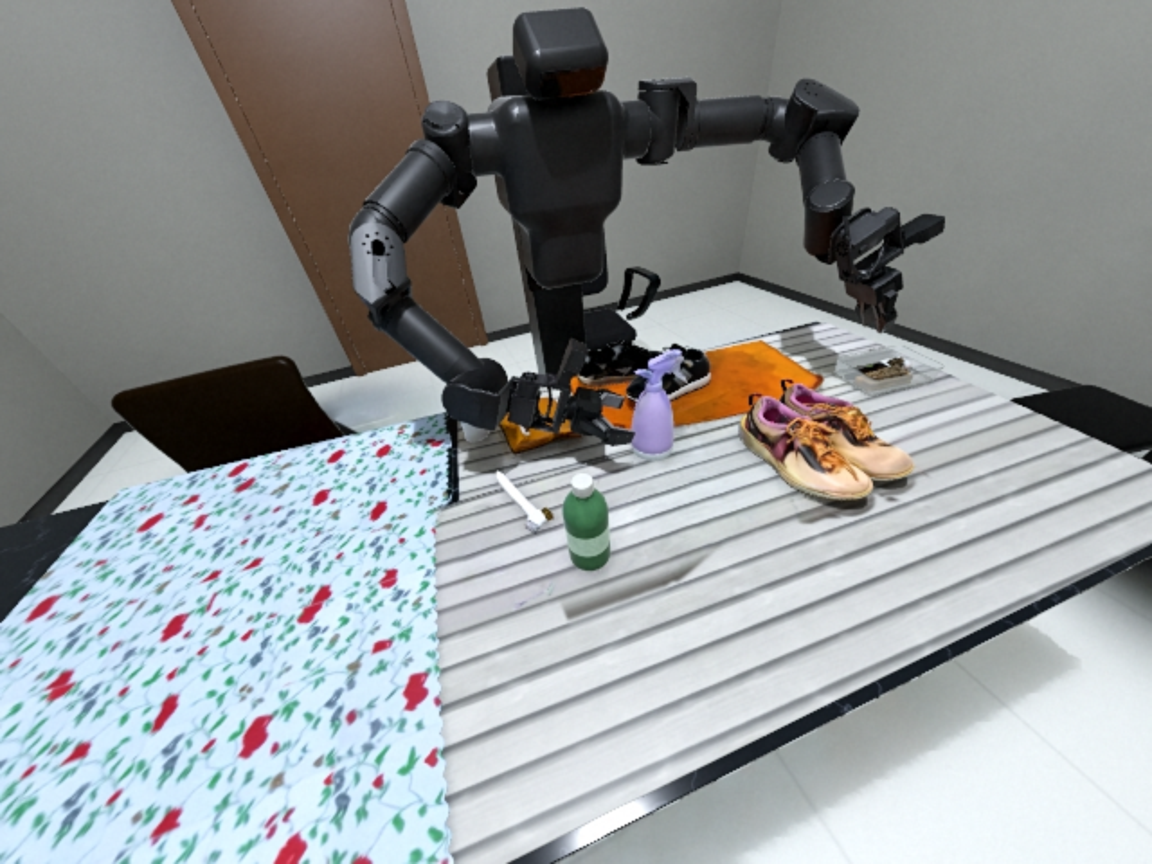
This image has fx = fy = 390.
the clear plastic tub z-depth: 89.1 centimeters
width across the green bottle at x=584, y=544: 6.0 centimeters
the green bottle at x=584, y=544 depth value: 53.6 centimeters
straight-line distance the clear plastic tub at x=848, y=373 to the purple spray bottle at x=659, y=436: 52.1 centimeters
